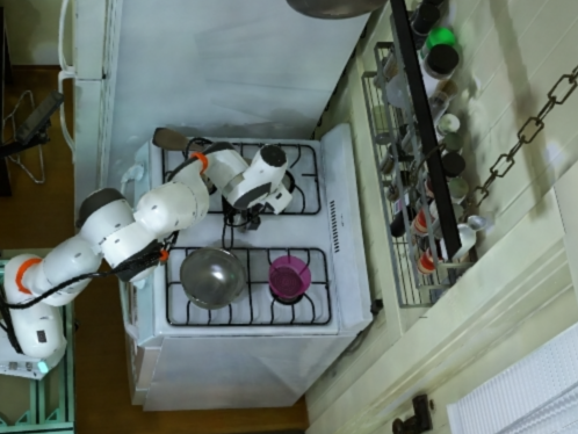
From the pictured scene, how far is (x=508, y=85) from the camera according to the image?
175.6 centimetres

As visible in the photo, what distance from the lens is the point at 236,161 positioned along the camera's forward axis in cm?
228.7

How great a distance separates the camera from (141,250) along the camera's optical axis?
198.4cm

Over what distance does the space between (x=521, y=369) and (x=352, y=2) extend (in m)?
0.834

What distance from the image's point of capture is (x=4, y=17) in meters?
3.351

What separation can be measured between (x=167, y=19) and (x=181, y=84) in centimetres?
30.6

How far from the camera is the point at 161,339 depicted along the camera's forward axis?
253.0 cm

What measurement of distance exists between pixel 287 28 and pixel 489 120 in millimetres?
727

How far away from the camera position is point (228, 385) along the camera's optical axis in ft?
9.996

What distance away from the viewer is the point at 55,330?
7.002ft

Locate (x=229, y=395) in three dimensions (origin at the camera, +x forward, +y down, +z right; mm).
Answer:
(3170, 607, -204)

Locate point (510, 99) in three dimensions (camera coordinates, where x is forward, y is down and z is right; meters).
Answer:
(1.753, -0.221, 0.414)

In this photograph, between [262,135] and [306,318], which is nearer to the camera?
[306,318]

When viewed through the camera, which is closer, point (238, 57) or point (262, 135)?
point (238, 57)

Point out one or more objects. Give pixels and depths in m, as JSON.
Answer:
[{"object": "metal container", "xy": [214, 282], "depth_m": 2.547}]

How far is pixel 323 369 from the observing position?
2.948 m

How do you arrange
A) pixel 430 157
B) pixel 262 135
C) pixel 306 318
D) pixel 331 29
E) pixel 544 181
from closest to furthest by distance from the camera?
pixel 430 157 → pixel 544 181 → pixel 331 29 → pixel 306 318 → pixel 262 135

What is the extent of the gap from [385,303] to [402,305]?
324 mm
